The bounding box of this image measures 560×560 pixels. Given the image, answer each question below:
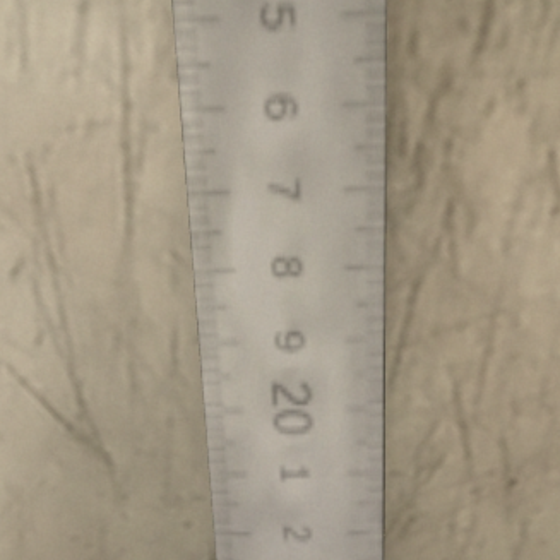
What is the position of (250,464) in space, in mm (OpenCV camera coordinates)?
(-4, 26, 94)

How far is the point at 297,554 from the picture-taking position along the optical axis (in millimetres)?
97

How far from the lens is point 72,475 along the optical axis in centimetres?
9.8

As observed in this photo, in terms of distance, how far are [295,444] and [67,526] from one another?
0.037 m

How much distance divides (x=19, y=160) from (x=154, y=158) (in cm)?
1.7

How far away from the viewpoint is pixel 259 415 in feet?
0.302

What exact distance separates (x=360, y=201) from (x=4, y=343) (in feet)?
0.172

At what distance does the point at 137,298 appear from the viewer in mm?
90

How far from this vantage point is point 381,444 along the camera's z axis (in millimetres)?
92

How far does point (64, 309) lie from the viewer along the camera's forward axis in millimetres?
91

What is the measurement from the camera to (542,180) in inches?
3.28

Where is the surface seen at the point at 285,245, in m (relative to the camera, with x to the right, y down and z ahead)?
(0.001, -0.004, 0.086)

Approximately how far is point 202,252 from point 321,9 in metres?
0.033

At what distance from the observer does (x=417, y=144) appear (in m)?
0.083

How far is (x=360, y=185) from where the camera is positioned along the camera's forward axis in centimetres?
8.4

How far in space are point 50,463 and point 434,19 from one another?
7.9cm

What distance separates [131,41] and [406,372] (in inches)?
2.16

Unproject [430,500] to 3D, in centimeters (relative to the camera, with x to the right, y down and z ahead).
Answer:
(2.2, 3.2, 9.5)
